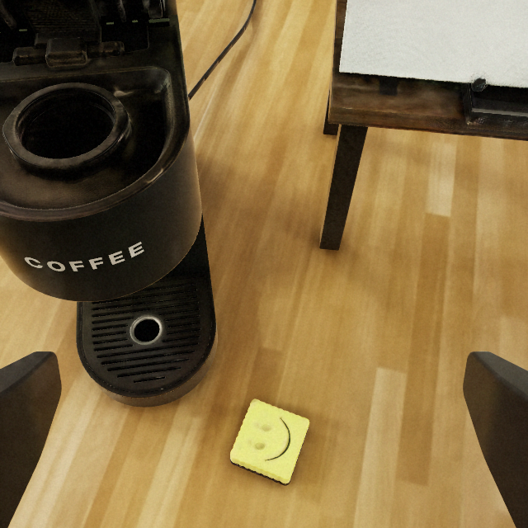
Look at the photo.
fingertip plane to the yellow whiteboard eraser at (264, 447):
25.0 centimetres
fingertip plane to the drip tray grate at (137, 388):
27.9 centimetres
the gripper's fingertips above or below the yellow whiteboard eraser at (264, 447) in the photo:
above
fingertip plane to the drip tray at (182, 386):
28.5 centimetres
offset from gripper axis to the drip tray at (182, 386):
6.7 centimetres left and 19.7 centimetres down
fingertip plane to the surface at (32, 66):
20.5 centimetres
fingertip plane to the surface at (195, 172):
19.5 centimetres
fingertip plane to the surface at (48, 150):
19.5 centimetres
